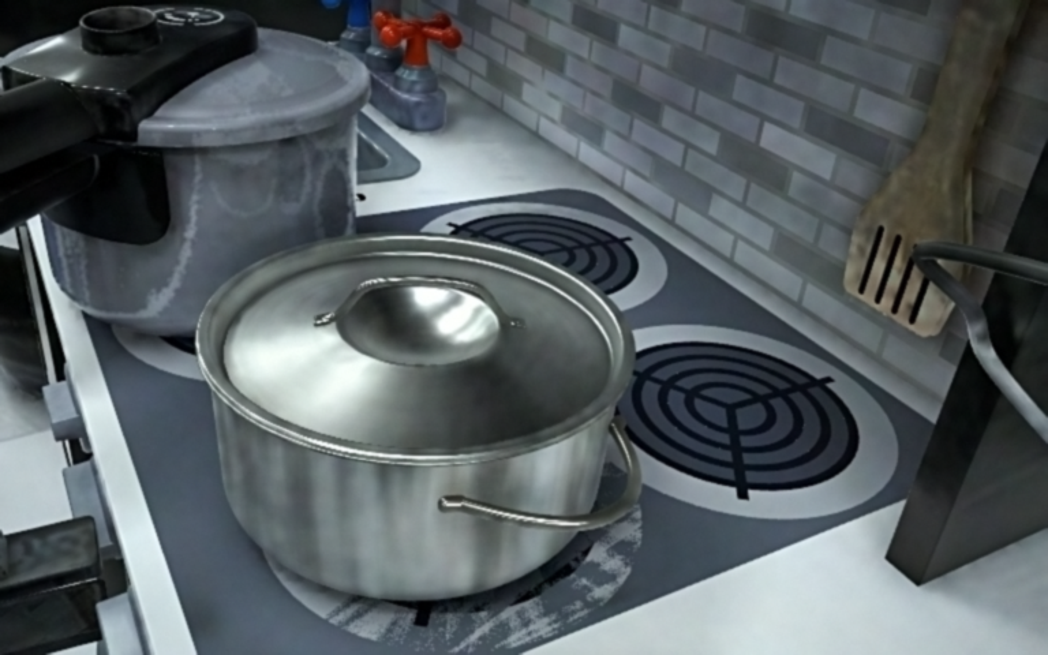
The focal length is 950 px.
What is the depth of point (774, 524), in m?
0.292
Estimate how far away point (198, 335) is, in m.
0.249
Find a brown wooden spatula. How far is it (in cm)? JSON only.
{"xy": [981, 56], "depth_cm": 30.6}
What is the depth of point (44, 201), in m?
0.278
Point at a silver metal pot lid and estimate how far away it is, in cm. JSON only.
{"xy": [511, 371], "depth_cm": 25.1}
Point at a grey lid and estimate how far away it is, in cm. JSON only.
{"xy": [163, 73], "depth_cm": 29.9}
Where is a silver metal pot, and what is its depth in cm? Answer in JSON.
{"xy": [298, 486], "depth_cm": 22.9}
